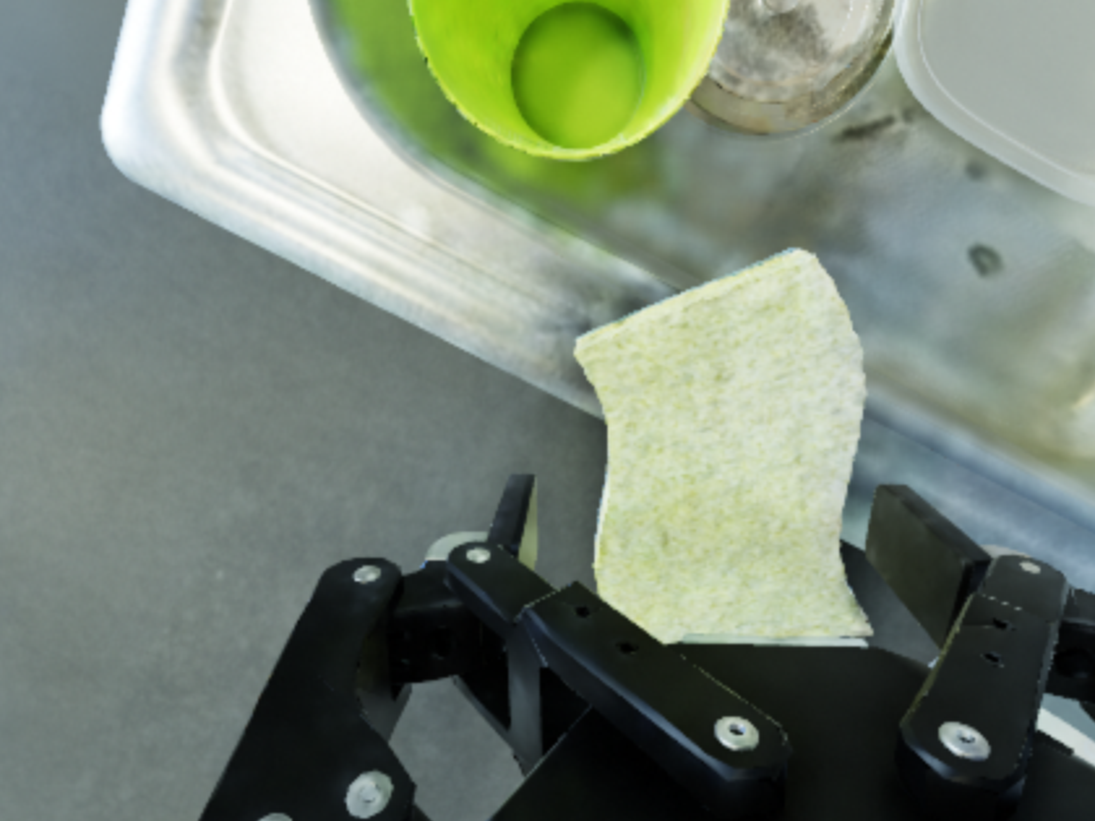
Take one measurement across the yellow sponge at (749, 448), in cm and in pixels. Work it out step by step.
Physical size ≈ 6.5 cm
Edge pixels: (608, 462), (857, 439)
Apparent size = √((857 − 608)² + (462 − 439)²) = 250 px
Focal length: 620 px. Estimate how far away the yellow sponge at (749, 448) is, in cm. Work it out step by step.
Depth = focal length × physical size ÷ apparent size = 620 × 6.5 ÷ 250 = 16.1 cm
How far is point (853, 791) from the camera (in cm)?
7.1
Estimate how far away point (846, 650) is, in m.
0.10
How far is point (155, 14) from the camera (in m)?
0.15
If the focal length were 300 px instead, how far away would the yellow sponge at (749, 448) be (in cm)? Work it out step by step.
Depth = focal length × physical size ÷ apparent size = 300 × 6.5 ÷ 250 = 7.8 cm
